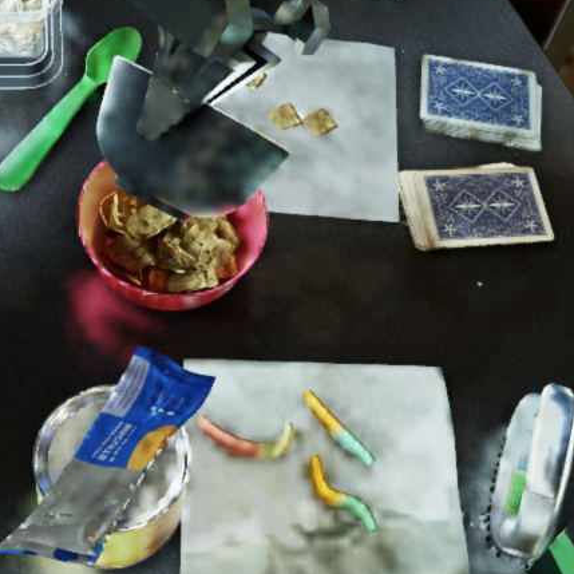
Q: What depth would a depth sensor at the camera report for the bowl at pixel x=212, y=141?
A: About 24.7 inches.
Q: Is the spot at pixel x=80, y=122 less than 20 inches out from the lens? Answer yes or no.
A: No.
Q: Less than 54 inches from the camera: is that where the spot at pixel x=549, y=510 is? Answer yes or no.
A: Yes.
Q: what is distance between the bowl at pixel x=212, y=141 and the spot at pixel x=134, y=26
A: About 11.3 inches.
